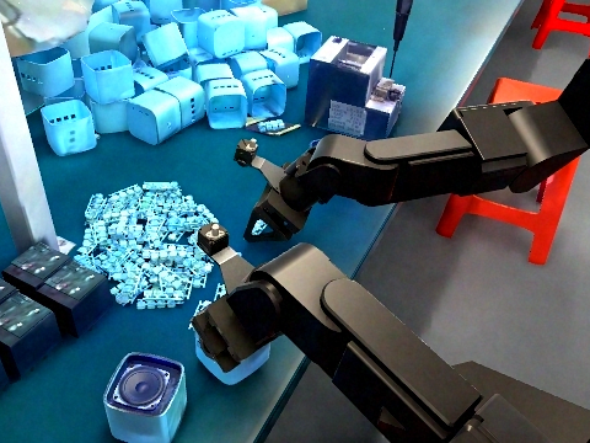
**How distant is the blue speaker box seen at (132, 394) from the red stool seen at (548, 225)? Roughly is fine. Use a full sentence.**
From the red stool seen at (548, 225) to the blue speaker box seen at (132, 394) it is 160 cm.

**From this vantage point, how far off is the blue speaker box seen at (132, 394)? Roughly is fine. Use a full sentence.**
Relative to the camera, the blue speaker box seen at (132, 394) sits at a depth of 61 cm.

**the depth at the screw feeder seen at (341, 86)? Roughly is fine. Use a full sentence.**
The depth at the screw feeder seen at (341, 86) is 109 cm.

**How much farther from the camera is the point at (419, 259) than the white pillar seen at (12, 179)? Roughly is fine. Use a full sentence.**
Relative to the camera, the point at (419, 259) is deeper than the white pillar seen at (12, 179) by 123 cm.

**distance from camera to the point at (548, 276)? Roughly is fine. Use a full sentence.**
The point at (548, 276) appears at a camera distance of 191 cm.

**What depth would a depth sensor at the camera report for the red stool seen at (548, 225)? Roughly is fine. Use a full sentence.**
Measured from the camera, the red stool seen at (548, 225) is 187 cm away.

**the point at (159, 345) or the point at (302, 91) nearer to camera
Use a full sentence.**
The nearer to the camera, of the point at (159, 345) and the point at (302, 91), is the point at (159, 345).

